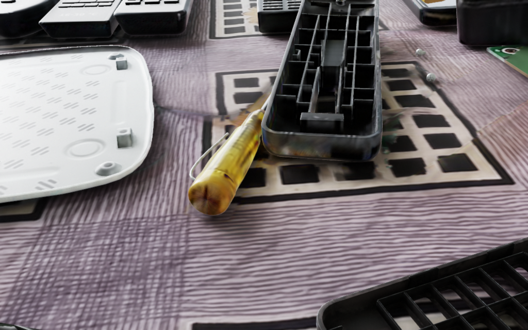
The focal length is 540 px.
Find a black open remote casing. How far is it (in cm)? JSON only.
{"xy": [349, 53], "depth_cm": 30.1}
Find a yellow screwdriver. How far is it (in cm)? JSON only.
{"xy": [220, 193], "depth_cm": 19.1}
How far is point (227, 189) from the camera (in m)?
0.193
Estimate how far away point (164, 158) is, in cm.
23.6
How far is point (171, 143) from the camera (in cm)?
24.8
